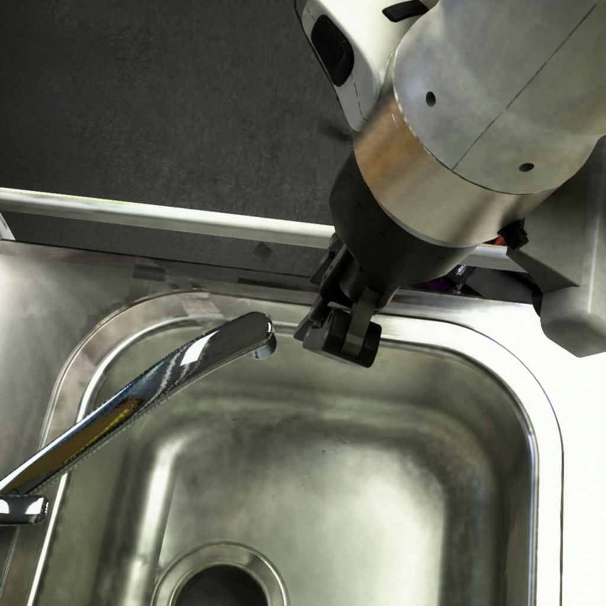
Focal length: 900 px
Prompt: checking depth order, the surface at (x=121, y=535) or the tap lever at (x=23, y=510) nearer the camera?
a. the surface at (x=121, y=535)
b. the tap lever at (x=23, y=510)
Response: b.

Prompt: Let me know the depth of the surface at (x=540, y=495).
a. 12 inches
b. 26 inches
Response: b.

Prompt: I'd like to know the distance between the surface at (x=371, y=10) and the tap lever at (x=23, y=510).
a. 14 inches
b. 34 inches
c. 22 inches
d. 53 inches
Response: a.

Prompt: Would the surface at (x=105, y=333) be farther from the viewpoint than the surface at (x=49, y=454)?
a. No
b. Yes
Response: b.

Prompt: How much distance lies between the surface at (x=540, y=495) and the surface at (x=450, y=574), point to point?
a. 6 inches
b. 16 inches
c. 10 inches
d. 4 inches
Response: a.

Prompt: How far back from the surface at (x=371, y=10) is the surface at (x=363, y=532) along the optical axis?
a. 16 inches
b. 11 inches
Response: a.

Prompt: depth from camera for the surface at (x=450, y=574)
a. 64 inches
b. 31 inches
Response: b.

